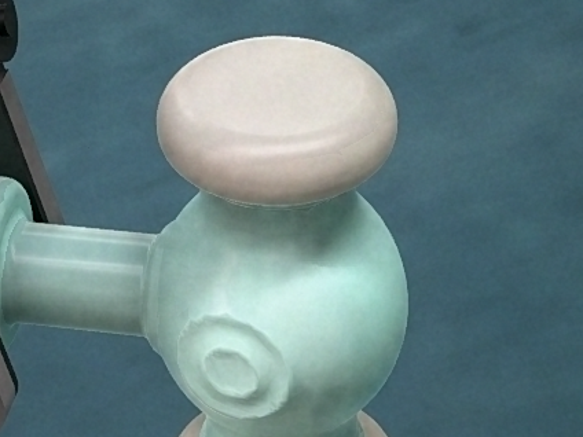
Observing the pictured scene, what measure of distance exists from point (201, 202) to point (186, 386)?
0.089ft

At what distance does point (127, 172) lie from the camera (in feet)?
2.718

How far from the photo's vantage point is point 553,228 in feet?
2.591

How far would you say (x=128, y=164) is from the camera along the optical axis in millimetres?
831

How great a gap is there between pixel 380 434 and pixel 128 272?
4.8 centimetres

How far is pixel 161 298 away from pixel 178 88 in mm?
32

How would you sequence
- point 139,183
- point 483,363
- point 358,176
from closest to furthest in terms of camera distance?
point 358,176 → point 483,363 → point 139,183

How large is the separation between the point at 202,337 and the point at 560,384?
0.223 m

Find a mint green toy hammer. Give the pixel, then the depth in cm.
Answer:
(244, 259), 53.1 cm

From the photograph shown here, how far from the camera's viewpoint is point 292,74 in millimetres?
531

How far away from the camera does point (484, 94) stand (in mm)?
834

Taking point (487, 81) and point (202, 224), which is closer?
point (202, 224)

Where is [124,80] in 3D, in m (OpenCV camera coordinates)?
(-0.038, -0.031, 0.859)

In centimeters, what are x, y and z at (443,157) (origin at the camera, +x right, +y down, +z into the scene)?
(3.2, -1.3, 81.7)

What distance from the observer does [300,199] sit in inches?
20.47

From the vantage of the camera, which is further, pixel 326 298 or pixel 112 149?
pixel 112 149

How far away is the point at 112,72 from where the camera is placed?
0.862 metres

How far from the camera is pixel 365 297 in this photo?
1.754 feet
